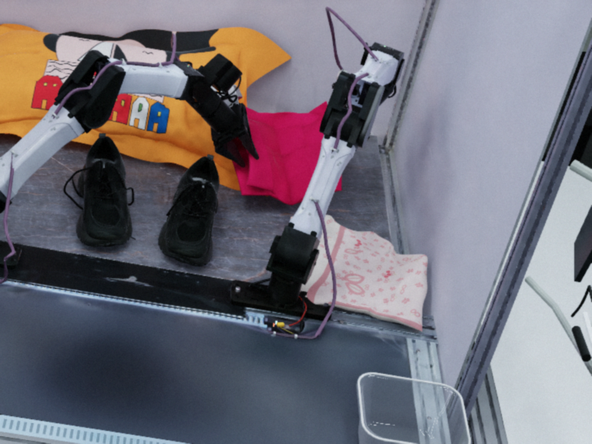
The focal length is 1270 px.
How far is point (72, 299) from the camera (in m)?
2.367
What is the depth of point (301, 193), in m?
2.750
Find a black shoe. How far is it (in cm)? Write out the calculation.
Pixel: (196, 224)
Edge pixels: (172, 206), (216, 212)
Apparent size = √((216 - 172)² + (212 - 206)²) = 44 px
True size ≈ 9.1 cm
Depth = focal length × true size / apparent size = 1270 × 9.1 / 44 = 262.7 cm
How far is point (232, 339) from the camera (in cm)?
237.3
